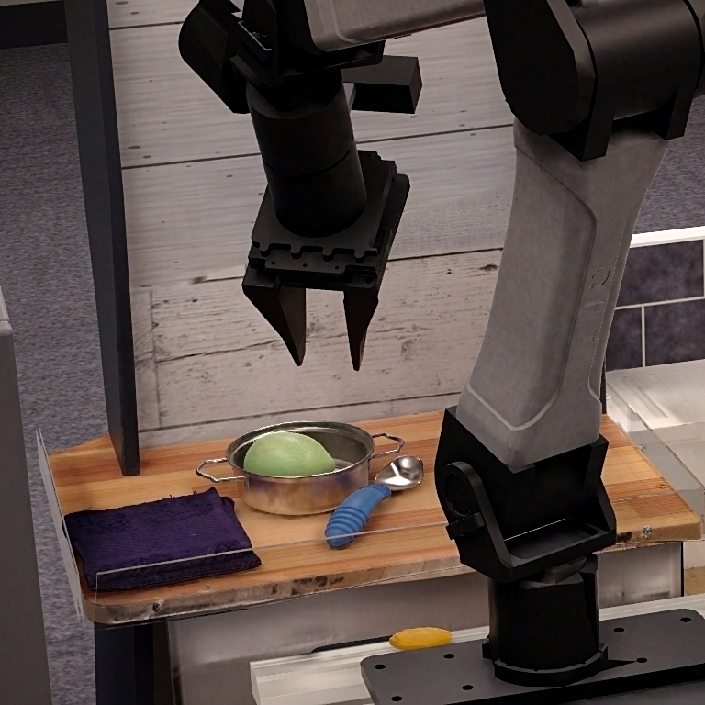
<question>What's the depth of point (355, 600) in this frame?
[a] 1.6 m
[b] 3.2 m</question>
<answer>a</answer>
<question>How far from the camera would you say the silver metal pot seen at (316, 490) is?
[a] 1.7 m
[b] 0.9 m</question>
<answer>a</answer>
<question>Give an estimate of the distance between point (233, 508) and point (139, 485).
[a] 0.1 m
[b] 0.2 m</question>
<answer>a</answer>
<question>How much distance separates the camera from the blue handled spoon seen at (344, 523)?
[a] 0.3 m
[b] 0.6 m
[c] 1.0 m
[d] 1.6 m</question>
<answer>d</answer>
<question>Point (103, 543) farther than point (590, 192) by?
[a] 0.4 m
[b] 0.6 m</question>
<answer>a</answer>
